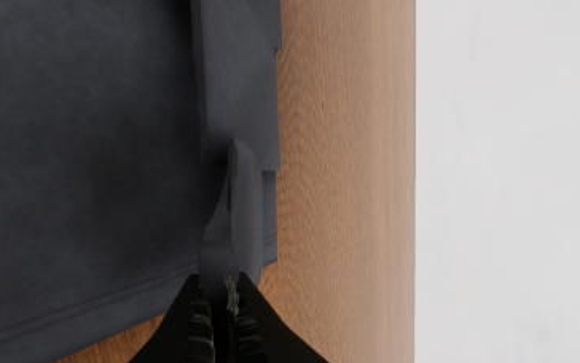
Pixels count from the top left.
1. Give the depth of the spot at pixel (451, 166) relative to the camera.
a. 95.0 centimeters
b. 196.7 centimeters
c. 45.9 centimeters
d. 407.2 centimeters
c. 45.9 centimeters
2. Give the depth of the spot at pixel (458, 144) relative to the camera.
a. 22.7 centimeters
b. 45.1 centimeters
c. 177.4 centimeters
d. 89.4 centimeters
b. 45.1 centimeters
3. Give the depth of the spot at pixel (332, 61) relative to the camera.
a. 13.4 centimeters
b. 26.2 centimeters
b. 26.2 centimeters
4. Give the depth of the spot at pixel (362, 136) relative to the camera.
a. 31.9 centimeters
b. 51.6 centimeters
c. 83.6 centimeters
a. 31.9 centimeters
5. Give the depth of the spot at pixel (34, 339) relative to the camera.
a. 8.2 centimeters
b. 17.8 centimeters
a. 8.2 centimeters
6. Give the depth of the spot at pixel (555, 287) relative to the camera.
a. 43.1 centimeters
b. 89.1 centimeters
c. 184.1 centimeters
a. 43.1 centimeters
